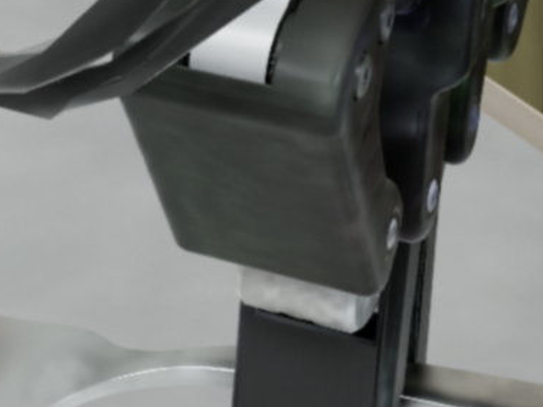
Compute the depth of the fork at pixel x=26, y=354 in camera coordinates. 593 millimetres
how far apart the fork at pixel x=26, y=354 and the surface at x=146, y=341 130 millimetres
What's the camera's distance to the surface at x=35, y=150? 777 millimetres
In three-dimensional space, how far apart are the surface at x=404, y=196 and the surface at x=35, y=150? 251 millimetres
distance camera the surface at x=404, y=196 533 millimetres
